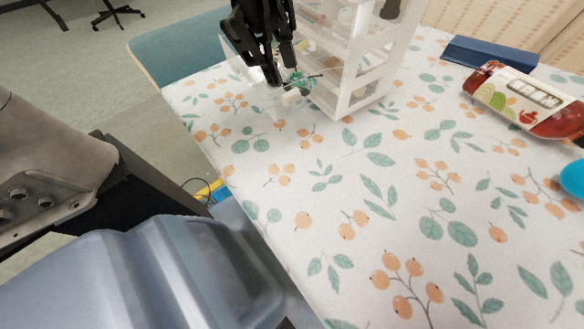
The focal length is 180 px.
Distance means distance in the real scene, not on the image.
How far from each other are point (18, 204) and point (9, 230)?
59mm

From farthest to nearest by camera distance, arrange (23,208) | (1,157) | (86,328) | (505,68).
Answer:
1. (505,68)
2. (23,208)
3. (1,157)
4. (86,328)

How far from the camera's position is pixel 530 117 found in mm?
306

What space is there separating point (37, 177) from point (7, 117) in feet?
0.258

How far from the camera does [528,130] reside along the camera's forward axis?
319mm

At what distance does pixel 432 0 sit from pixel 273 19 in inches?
32.44

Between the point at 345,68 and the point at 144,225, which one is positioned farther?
the point at 144,225

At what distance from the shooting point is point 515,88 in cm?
31.5

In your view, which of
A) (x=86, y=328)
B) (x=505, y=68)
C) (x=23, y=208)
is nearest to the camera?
(x=86, y=328)

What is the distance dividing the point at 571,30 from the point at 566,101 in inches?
18.22

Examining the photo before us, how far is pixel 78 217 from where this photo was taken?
31.7 centimetres

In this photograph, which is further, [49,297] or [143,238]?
[143,238]

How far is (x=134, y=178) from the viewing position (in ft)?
1.136

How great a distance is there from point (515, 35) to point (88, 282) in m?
1.128

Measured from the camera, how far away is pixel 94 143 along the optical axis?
0.321m

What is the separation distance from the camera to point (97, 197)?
1.000 feet

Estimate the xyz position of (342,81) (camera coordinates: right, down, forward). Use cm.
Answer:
(8.1, -13.3, 29.7)

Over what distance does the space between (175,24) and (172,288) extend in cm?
82.2

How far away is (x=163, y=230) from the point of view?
1.083 ft

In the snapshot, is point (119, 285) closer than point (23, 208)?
Yes

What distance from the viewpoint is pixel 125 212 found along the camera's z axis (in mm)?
375

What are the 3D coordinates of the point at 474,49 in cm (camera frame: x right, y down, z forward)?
(40.8, -25.6, 41.3)

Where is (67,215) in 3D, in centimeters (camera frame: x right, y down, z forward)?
(-34.7, 7.8, 28.6)
